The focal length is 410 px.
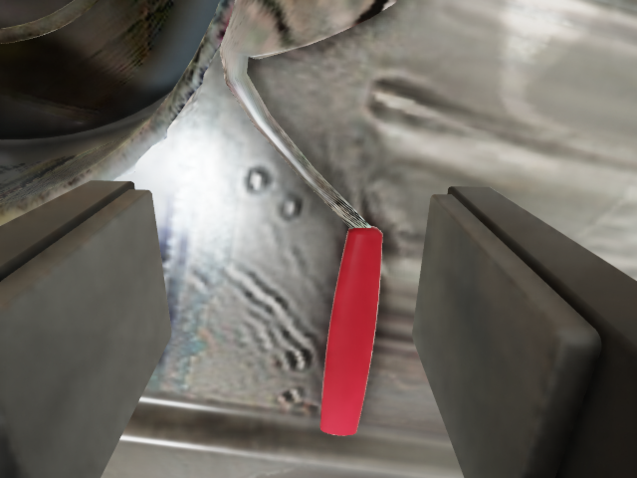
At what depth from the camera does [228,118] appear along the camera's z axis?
0.10 metres

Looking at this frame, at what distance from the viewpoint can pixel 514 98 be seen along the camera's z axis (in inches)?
3.81

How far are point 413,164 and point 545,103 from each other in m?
0.03

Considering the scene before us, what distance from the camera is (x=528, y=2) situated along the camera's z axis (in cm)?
9.0

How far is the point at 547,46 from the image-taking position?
9.3 cm

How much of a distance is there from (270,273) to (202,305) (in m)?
0.02

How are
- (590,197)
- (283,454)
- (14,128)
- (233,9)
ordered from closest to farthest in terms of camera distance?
1. (233,9)
2. (590,197)
3. (283,454)
4. (14,128)

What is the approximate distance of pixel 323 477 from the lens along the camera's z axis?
138mm

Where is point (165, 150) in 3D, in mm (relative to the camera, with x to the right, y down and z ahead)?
(-37, -21, 100)

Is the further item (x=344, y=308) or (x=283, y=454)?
(x=283, y=454)

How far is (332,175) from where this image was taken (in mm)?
103

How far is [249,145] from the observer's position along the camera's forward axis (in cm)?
10.0

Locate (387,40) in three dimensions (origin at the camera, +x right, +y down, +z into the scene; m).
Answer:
(0.015, -0.044, 0.091)

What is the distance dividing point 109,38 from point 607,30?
15.0cm

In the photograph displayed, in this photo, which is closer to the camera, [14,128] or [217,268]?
[217,268]

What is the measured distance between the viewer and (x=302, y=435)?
0.445 feet

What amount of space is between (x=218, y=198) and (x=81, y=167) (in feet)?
0.15

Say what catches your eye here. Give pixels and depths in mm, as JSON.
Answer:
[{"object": "red-handled spoon", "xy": [341, 400], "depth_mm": 125}]
